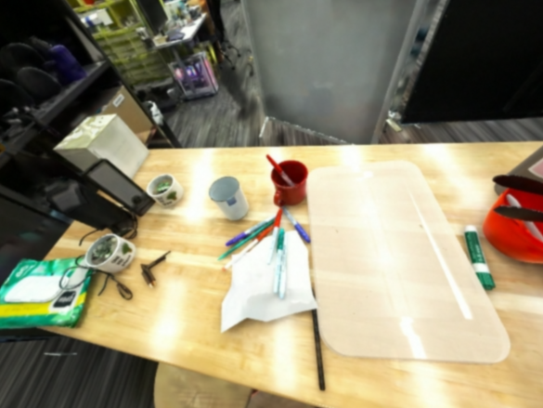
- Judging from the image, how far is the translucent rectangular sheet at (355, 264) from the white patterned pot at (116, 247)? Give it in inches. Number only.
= 21.5
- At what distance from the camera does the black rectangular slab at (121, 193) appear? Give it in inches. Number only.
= 19.4
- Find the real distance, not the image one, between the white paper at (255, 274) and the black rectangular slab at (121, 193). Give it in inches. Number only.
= 16.1
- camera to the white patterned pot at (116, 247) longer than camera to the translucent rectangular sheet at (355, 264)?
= yes
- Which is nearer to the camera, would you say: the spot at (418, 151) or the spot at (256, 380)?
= spot at (256, 380)
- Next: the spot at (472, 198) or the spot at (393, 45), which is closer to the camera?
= spot at (472, 198)
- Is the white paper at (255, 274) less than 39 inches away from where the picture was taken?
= yes
